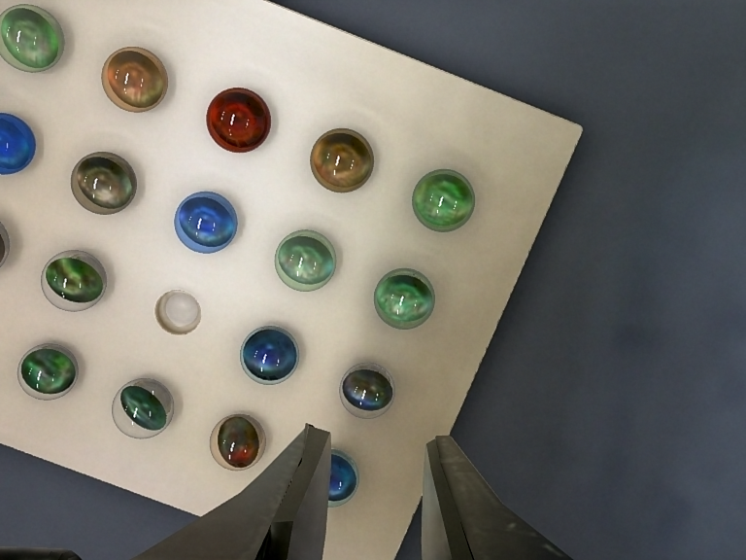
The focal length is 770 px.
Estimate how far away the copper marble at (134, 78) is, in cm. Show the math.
Physical size ~ 1.4 cm
Edge pixels: (112, 102), (157, 56)
Apparent size = sqrt((157 - 112)**2 + (102 - 56)**2) = 64 px
Distance from the camera = focal length * physical size / apparent size = 770 * 1.4 / 64 = 16.8 cm
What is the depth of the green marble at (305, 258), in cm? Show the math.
Physical size ~ 1.4 cm
Edge pixels: (305, 229), (305, 291)
Apparent size = 291 - 229 = 62 px
Distance from the camera = focal length * physical size / apparent size = 770 * 1.4 / 62 = 17.4 cm
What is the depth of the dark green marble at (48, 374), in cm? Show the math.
Physical size ~ 1.3 cm
Edge pixels: (48, 343), (48, 400)
Apparent size = 400 - 343 = 57 px
Distance from the camera = focal length * physical size / apparent size = 770 * 1.3 / 57 = 17.6 cm
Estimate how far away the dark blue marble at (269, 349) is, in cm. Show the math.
Physical size ~ 1.4 cm
Edge pixels: (269, 325), (269, 384)
Apparent size = 384 - 325 = 59 px
Distance from the camera = focal length * physical size / apparent size = 770 * 1.4 / 59 = 18.3 cm
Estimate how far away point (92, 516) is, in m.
0.207
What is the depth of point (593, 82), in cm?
17.8
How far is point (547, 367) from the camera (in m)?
0.193
